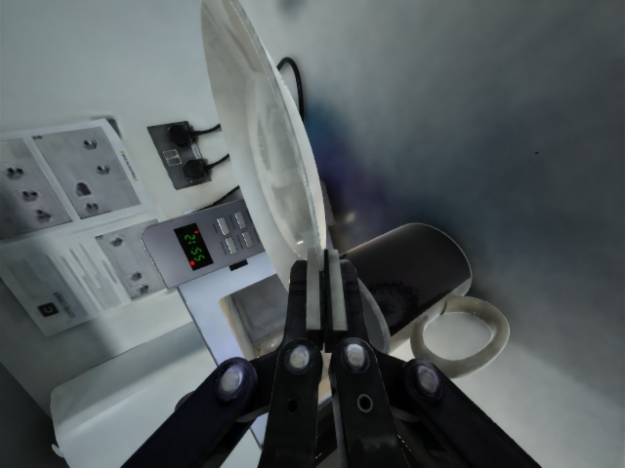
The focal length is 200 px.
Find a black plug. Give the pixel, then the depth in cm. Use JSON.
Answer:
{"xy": [188, 171], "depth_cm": 47.5}

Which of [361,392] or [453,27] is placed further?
[453,27]

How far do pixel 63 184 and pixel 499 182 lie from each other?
2.279 ft

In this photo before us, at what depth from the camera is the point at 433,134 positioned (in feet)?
0.519

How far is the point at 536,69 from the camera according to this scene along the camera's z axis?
103mm

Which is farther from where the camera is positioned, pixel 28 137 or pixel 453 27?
pixel 28 137

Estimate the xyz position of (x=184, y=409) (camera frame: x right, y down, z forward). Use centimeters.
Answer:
(-3.1, 4.3, 4.9)

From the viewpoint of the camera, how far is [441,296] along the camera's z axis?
0.153 meters

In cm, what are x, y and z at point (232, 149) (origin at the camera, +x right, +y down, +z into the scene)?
(-8.1, -8.6, 20.5)

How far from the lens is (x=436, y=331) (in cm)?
23.2

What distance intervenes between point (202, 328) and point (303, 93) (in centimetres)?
37.4

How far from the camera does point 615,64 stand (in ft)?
0.277

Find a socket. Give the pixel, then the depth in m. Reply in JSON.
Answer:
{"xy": [162, 146], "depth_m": 0.468}

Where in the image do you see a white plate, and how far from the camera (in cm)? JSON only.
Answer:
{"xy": [293, 214], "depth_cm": 13.8}

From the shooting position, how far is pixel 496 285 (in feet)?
0.513

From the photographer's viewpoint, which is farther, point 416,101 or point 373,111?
point 373,111

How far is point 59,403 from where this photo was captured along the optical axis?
413 mm

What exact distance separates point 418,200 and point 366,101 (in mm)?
112

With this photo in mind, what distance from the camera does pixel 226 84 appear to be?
15.0 cm

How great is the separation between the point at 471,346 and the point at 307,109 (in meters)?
0.358
